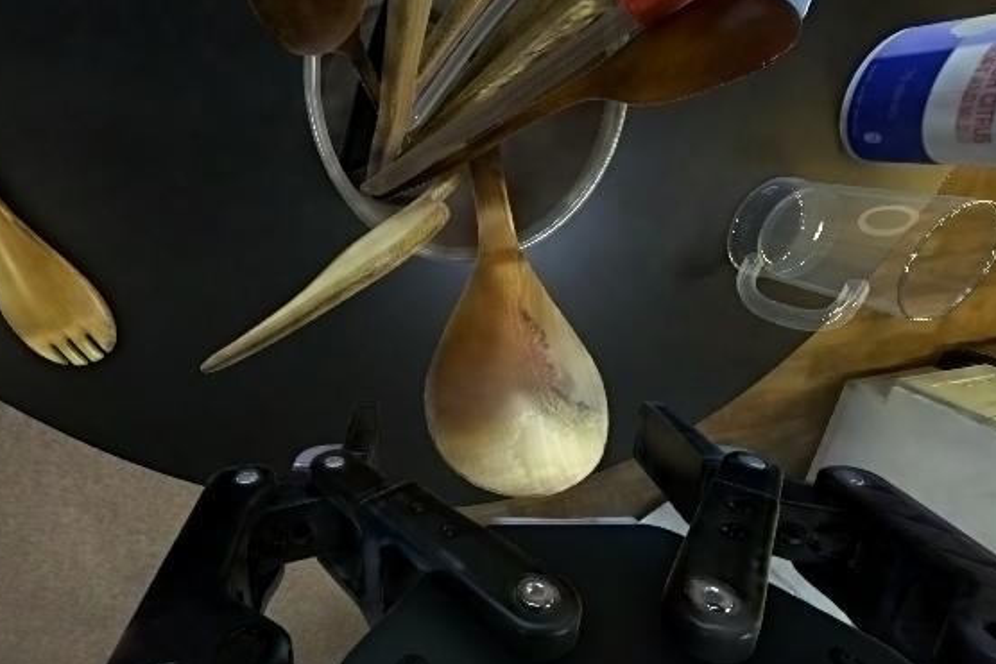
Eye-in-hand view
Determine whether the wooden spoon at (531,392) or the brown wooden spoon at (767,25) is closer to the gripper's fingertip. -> The nearer one: the wooden spoon.
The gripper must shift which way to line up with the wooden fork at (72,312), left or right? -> Looks like left.
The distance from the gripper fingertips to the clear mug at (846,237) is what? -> I'd put it at 36.6 centimeters.
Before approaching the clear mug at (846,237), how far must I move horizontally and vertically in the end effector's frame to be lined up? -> Move the gripper 29.9 centimeters to the right and 4.5 centimeters up.
